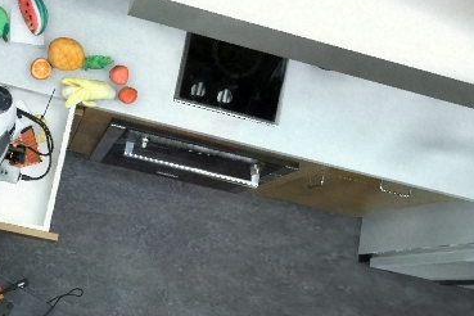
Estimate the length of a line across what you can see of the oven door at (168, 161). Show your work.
True size ≈ 56.1 cm
Edges: (96, 143), (260, 184)
Apparent size = √((260 - 96)² + (184 - 143)²) = 169 px
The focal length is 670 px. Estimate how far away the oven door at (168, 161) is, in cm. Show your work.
Distance = focal length × true size / apparent size = 670 × 56.1 / 169 = 222.4 cm
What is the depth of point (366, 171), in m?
1.951
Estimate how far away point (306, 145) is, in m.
1.925
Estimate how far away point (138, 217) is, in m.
2.690
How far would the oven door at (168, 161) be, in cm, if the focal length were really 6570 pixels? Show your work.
Distance = focal length × true size / apparent size = 6570 × 56.1 / 169 = 2180.9 cm
